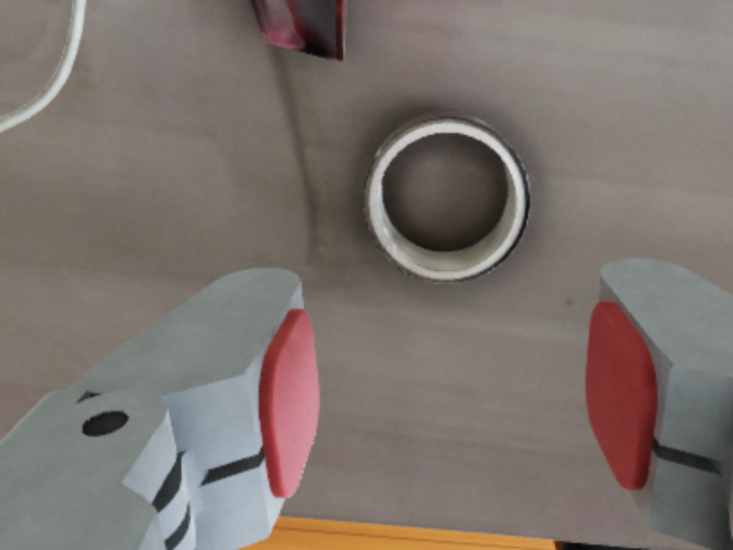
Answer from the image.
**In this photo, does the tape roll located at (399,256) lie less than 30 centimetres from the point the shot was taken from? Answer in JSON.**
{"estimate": true}

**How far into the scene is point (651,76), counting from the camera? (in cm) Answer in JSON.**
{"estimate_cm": 17.4}

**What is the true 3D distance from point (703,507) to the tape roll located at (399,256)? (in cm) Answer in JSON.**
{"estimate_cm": 10.1}

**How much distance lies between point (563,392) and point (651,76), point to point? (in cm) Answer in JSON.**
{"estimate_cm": 10.5}

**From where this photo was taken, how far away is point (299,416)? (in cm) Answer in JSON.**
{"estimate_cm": 12.4}

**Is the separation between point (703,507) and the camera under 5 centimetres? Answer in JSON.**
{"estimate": false}

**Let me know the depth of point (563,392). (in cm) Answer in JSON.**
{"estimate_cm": 20.9}

